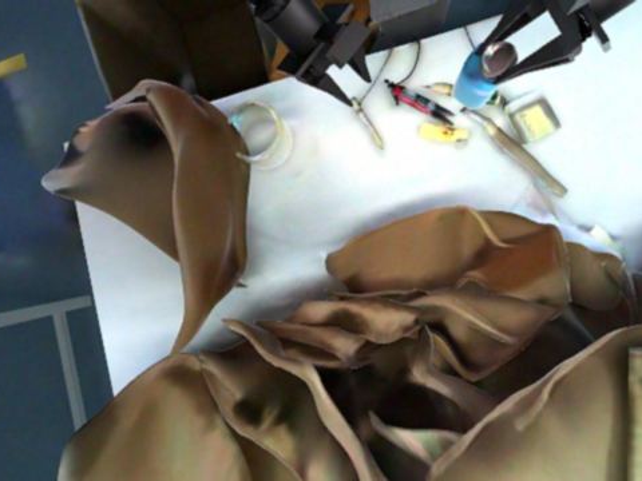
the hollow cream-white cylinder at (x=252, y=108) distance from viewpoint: 640 mm.
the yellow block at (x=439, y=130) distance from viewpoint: 647 mm.
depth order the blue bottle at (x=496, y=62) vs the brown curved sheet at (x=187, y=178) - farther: The brown curved sheet.
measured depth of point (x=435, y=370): 486 mm.
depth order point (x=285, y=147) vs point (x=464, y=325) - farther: Point (x=285, y=147).
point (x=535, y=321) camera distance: 491 mm.
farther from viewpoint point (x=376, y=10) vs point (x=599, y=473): Point (x=376, y=10).
